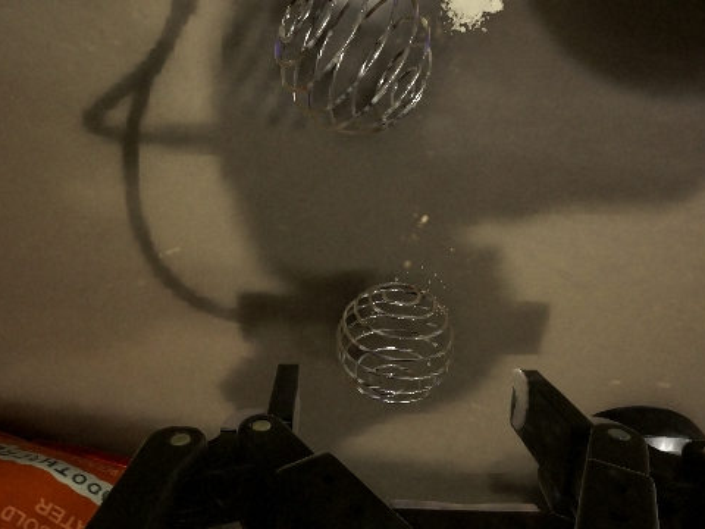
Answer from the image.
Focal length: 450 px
In this image, the depth of the silver wire whisk ball @ (303, 11) is roughly 0.140 metres.
In this image, the depth of the spot at (159, 187) is roughly 0.206 metres.
In this image, the depth of the spot at (577, 372) is roughly 0.253 metres.
In this image, the depth of the spot at (495, 28) is roughly 0.181 metres.
In this image, the depth of the spot at (221, 231) is roughly 0.216 metres.
In this image, the depth of the spot at (279, 429) is roughly 0.108 metres.
The range from the camera to the spot at (341, 252) is 0.221 metres.
